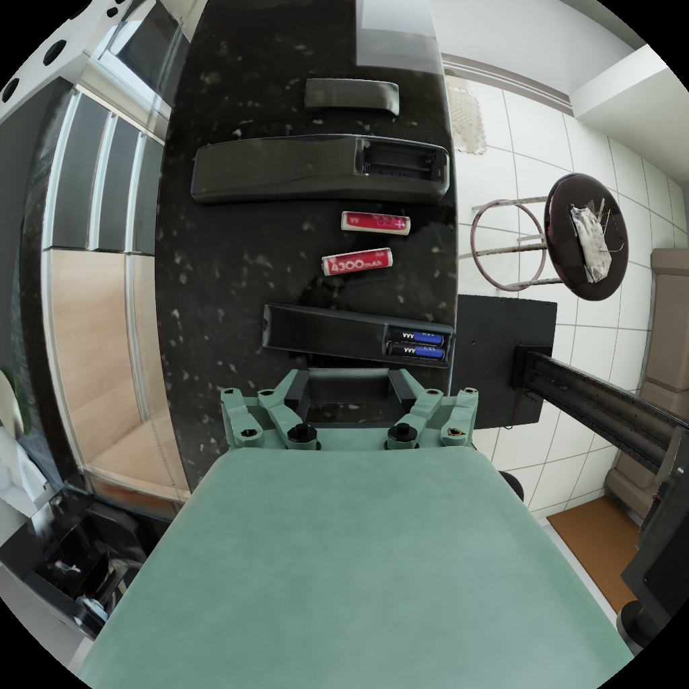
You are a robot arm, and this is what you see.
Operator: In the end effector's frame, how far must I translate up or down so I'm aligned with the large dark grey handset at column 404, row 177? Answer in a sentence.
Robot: Shift 14.2 cm up.
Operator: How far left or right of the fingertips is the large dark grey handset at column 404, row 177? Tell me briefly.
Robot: Looks like 3.8 cm to the right.
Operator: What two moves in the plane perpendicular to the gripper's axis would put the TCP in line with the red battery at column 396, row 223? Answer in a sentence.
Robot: In the gripper frame, pointing the fingers straight at the red battery at column 396, row 223 calls for a shift of 3.5 cm to the right and 11.2 cm up.
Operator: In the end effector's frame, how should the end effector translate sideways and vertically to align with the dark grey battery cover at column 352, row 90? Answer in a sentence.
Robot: You'd move 0.3 cm to the right and 23.2 cm up.
